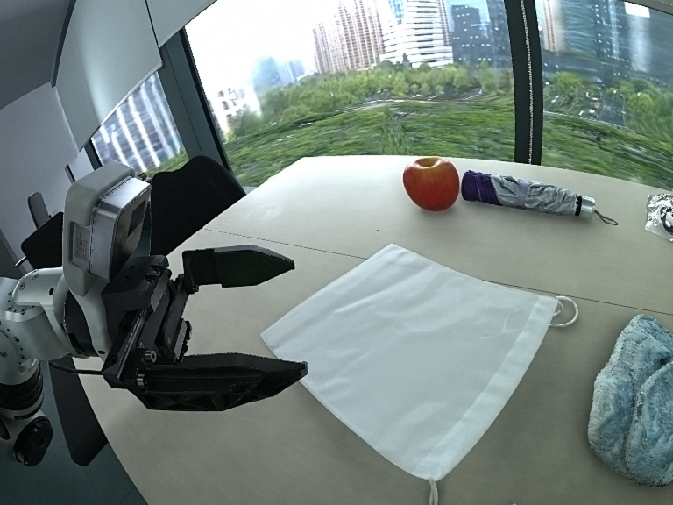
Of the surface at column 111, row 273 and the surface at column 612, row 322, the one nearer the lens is the surface at column 111, row 273.
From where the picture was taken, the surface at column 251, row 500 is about 17.0 centimeters away.
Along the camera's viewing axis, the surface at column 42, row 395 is 14.1 centimeters out.
